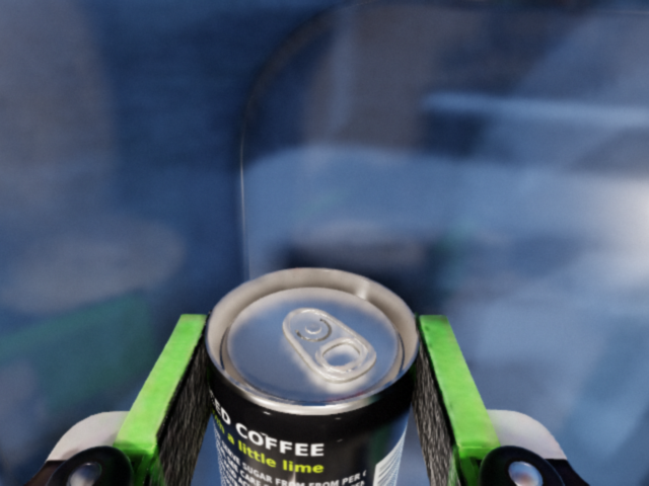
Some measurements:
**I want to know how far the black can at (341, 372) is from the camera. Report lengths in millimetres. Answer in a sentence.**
The camera sees the black can at (341, 372) at a depth of 87 mm.

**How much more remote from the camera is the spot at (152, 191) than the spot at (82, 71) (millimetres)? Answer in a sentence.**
From the viewpoint, the spot at (152, 191) is farther than the spot at (82, 71) by approximately 29 mm.

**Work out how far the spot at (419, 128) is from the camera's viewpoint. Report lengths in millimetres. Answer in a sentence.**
The distance from the camera to the spot at (419, 128) is 98 mm.

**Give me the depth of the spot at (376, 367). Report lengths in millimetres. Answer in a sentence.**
The image puts the spot at (376, 367) at a depth of 90 mm.

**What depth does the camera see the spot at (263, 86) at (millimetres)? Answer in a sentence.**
Seen from the camera, the spot at (263, 86) lies at a depth of 105 mm.

